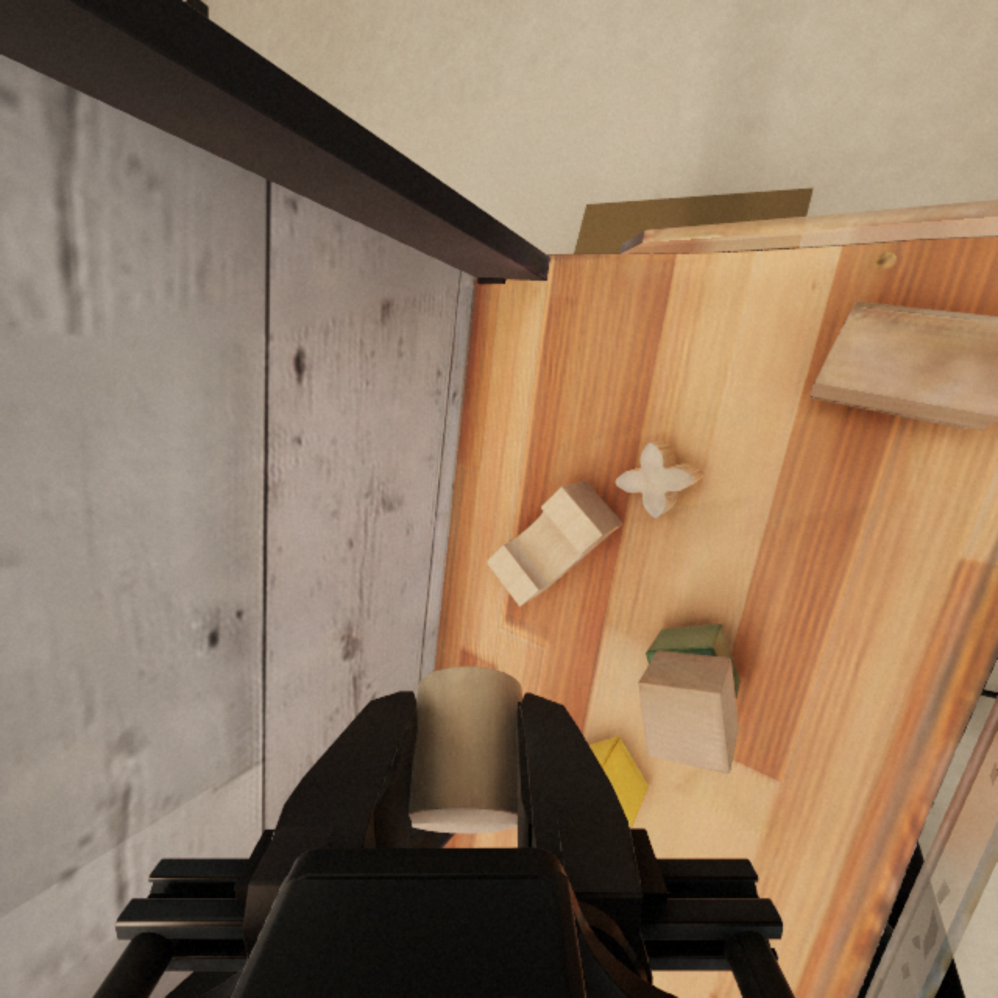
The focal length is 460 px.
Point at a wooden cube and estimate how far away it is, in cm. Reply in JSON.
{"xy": [683, 704], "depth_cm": 16.5}
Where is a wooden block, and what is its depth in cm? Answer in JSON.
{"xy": [530, 555], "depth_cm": 23.5}
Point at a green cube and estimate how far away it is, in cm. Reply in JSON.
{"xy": [688, 643], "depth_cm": 19.7}
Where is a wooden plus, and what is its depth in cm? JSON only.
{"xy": [658, 476], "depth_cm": 19.3}
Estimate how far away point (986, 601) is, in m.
0.162
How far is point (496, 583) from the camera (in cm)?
27.6
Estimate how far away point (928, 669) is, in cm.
17.3
